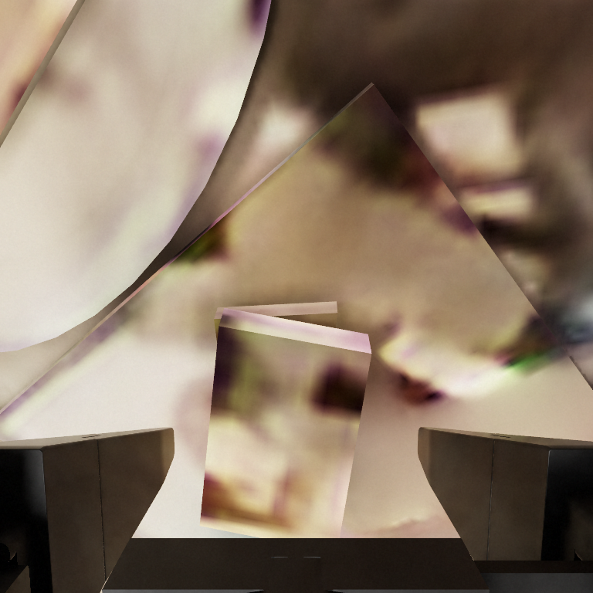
Query: how much do i slide the jaws over and up or down so they're lined up on the wooden offcut at [272, 407]
Result: 0.9cm to the left; 0.8cm up
Query: what's the in-plane offset to point [38, 226] from the tool tip's line
a. 9.6cm to the right; 7.4cm up b. 9.6cm to the left; 7.4cm up c. 9.6cm to the right; 7.4cm down d. 9.6cm to the left; 7.4cm down
Result: b. 9.6cm to the left; 7.4cm up
Query: At what distance from the camera does the wooden offcut at [272, 407] appear?
a. 17.3cm b. 8.3cm
Result: a. 17.3cm
Query: where's point [162, 293] from the tool tip, lateral vertical and depth
a. 5.3cm to the right; 4.8cm down; 2.5cm forward b. 5.3cm to the left; 4.8cm up; 2.5cm forward c. 5.3cm to the left; 4.8cm down; 2.5cm forward d. 5.3cm to the right; 4.8cm up; 2.5cm forward
Result: b. 5.3cm to the left; 4.8cm up; 2.5cm forward
Query: How would the gripper need to translate, in its own coordinates, for its tips to touch point [239, 297]?
a. 2.2cm to the right; 4.7cm down; 2.5cm forward b. 2.2cm to the left; 4.7cm up; 2.5cm forward c. 2.2cm to the left; 4.7cm down; 2.5cm forward d. 2.2cm to the right; 4.7cm up; 2.5cm forward
Result: b. 2.2cm to the left; 4.7cm up; 2.5cm forward
